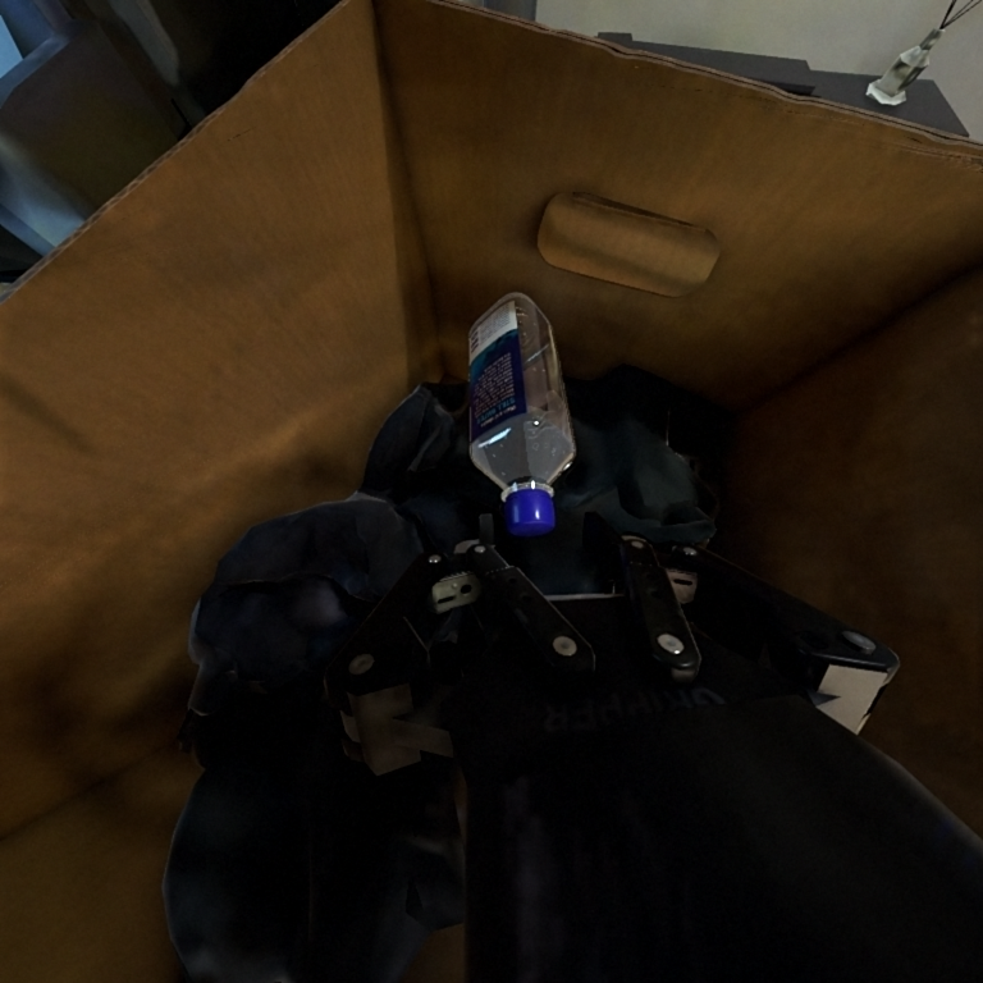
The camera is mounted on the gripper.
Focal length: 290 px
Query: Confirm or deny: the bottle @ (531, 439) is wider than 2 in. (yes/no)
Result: Yes
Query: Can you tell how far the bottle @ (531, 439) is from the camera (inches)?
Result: 6.5 in
